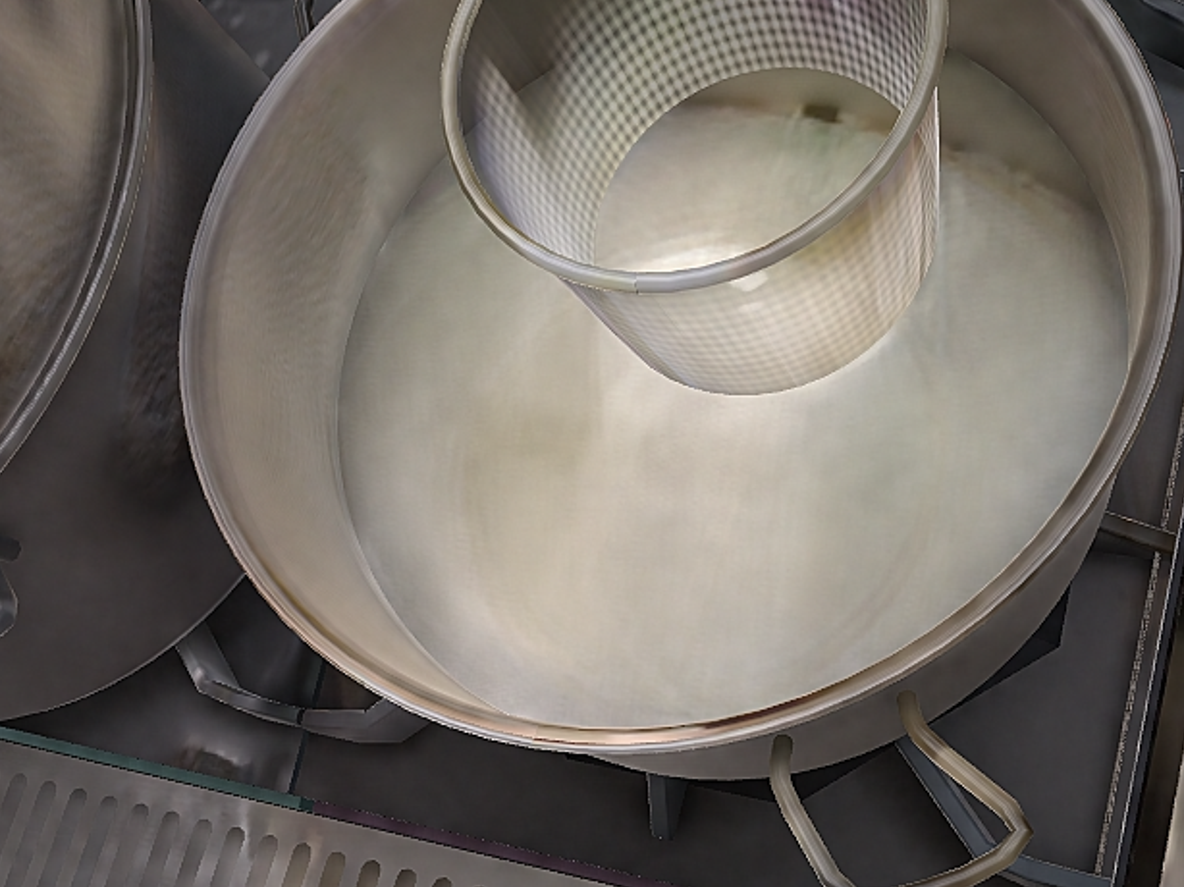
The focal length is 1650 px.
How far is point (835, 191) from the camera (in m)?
0.542
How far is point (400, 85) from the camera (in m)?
0.557
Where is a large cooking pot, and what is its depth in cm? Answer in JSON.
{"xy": [1005, 398], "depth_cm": 50.9}
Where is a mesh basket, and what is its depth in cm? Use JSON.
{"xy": [583, 37], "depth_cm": 51.9}
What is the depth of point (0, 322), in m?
0.469
